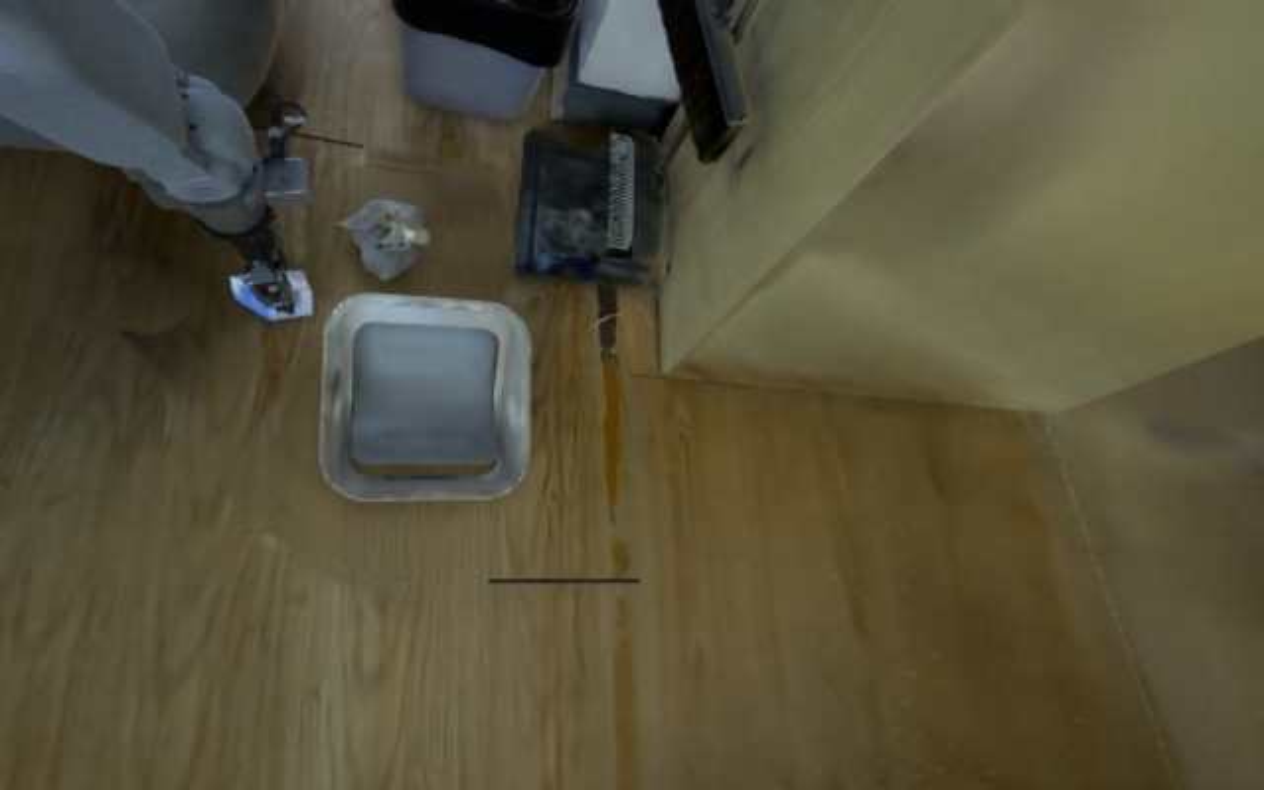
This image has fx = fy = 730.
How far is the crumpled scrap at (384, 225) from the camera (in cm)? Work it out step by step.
Physical size ≈ 9.7 cm
Opposite edges: (369, 202), (410, 265)
Apparent size = sqrt((410 - 369)^2 + (265 - 202)^2) = 75 px
Distance from the camera = focal length * physical size / apparent size = 730 * 9.7 / 75 = 94.4 cm
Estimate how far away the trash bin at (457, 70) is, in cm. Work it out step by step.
Physical size ≈ 19.5 cm
Opposite edges: (401, 57), (530, 100)
Apparent size = sqrt((530 - 401)^2 + (100 - 57)^2) = 136 px
Distance from the camera = focal length * physical size / apparent size = 730 * 19.5 / 136 = 104.7 cm
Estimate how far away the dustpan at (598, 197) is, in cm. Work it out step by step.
Physical size ≈ 22.5 cm
Opposite edges: (519, 191), (663, 203)
Apparent size = sqrt((663 - 519)^2 + (203 - 191)^2) = 144 px
Distance from the camera = focal length * physical size / apparent size = 730 * 22.5 / 144 = 114.1 cm
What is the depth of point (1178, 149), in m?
0.639
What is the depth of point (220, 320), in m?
0.912
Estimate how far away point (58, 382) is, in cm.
83.0
